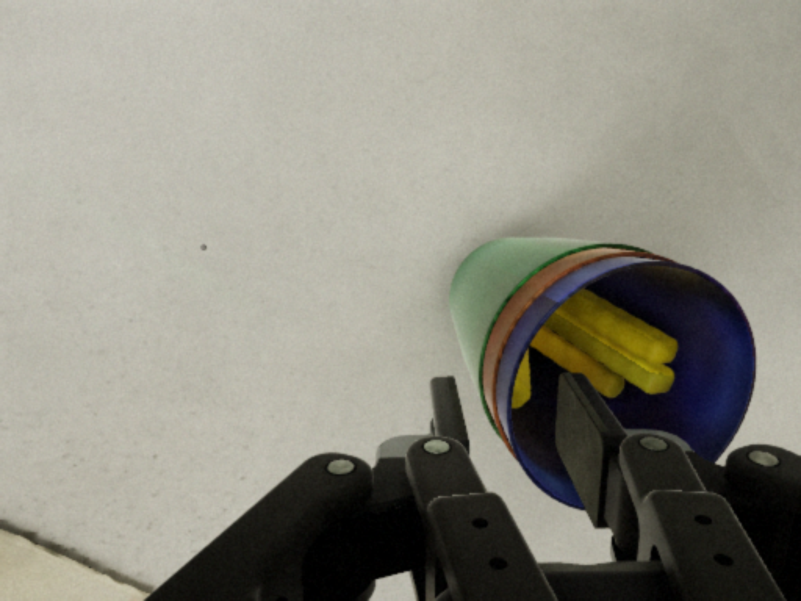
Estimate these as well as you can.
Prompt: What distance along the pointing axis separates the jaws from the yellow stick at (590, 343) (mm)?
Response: 68

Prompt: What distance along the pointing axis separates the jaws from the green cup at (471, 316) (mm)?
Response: 57

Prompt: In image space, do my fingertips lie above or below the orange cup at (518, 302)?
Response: below

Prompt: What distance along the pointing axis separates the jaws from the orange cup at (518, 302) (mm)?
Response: 28

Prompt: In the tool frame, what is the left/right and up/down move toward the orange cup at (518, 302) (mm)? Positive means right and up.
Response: [8, 20]

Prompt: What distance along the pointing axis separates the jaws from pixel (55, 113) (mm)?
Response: 89

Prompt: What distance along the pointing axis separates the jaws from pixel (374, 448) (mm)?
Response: 111

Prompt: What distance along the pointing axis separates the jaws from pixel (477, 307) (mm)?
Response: 55

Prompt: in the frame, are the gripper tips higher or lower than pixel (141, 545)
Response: higher

